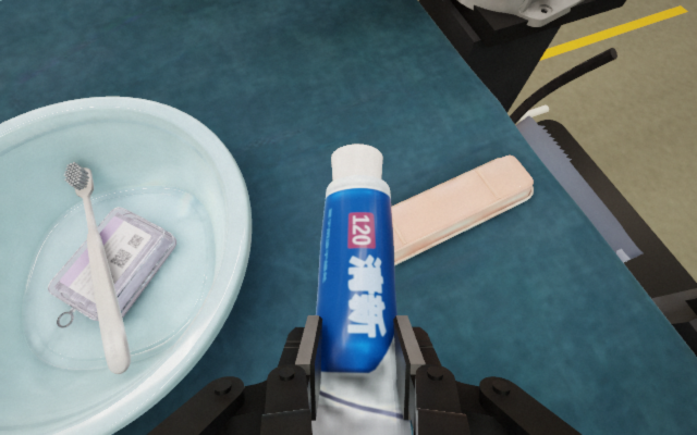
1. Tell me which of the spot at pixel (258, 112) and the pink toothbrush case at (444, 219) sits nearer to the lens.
The pink toothbrush case at (444, 219).
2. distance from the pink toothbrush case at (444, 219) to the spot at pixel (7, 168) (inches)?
14.6 inches.
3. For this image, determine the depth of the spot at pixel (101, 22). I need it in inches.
17.3 inches.
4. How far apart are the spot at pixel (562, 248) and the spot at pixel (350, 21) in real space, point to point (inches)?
14.3 inches.
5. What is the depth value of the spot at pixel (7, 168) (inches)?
11.1 inches.
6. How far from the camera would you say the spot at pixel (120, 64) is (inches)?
16.1 inches.
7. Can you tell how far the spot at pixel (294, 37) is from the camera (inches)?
16.8 inches.
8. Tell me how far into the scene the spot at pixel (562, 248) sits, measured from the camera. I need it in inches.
12.4 inches.
